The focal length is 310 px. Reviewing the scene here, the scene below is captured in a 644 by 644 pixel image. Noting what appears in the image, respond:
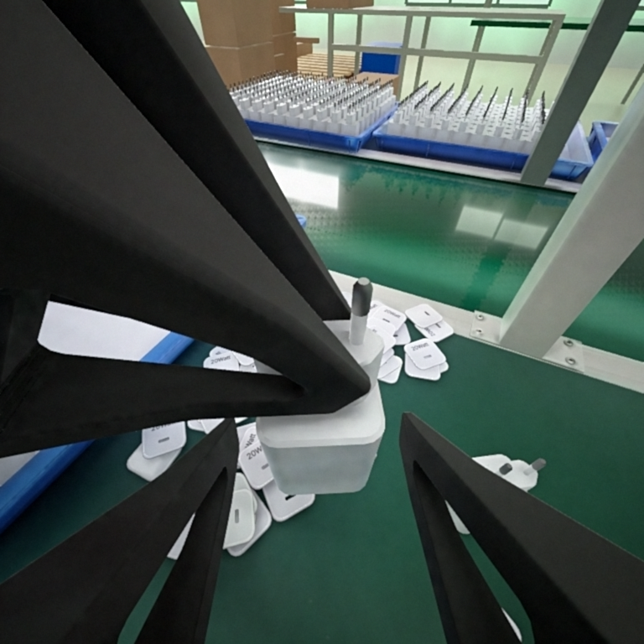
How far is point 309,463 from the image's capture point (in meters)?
0.083

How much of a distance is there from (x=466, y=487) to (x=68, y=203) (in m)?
0.074

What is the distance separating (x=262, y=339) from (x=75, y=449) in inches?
9.96

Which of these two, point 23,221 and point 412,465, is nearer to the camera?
point 23,221

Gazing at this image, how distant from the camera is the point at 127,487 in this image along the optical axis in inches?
8.69

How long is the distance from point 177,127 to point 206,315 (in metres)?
0.032

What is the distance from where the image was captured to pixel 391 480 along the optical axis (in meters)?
0.224

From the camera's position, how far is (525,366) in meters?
0.291

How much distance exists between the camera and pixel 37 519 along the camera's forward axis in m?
0.208

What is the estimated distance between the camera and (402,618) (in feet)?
0.574

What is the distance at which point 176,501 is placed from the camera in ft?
0.200

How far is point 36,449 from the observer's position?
0.169 feet

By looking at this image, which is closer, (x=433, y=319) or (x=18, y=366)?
(x=18, y=366)

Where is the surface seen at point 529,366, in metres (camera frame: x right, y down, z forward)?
(0.196, 0.042, 0.292)

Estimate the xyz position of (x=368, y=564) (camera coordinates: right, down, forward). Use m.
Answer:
(0.029, 0.150, 0.191)

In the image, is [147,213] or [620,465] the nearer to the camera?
[147,213]

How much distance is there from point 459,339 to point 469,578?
0.264m
